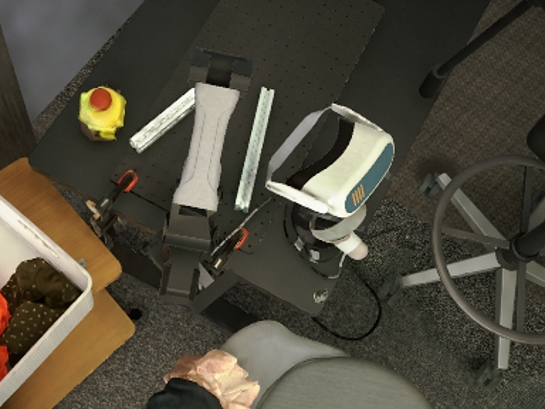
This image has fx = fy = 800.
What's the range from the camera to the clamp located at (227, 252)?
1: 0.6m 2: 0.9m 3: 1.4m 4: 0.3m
3
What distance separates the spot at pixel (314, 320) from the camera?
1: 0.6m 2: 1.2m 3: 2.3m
3
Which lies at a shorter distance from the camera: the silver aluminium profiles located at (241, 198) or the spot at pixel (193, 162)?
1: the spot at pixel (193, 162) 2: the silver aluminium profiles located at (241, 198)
1
